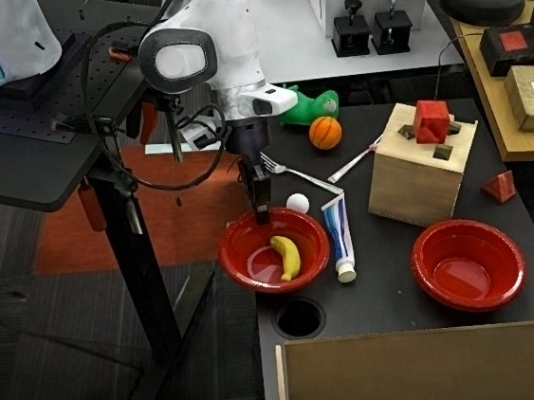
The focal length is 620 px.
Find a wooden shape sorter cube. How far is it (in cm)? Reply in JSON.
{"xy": [431, 187], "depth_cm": 102.1}
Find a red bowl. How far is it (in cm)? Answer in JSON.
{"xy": [260, 271], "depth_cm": 102.4}
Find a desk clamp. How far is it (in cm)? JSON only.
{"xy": [390, 35], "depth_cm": 160.7}
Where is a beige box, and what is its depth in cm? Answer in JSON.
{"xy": [527, 84], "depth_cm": 124.1}
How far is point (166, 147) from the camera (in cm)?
234.5
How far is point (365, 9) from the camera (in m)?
1.604
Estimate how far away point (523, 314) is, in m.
0.977
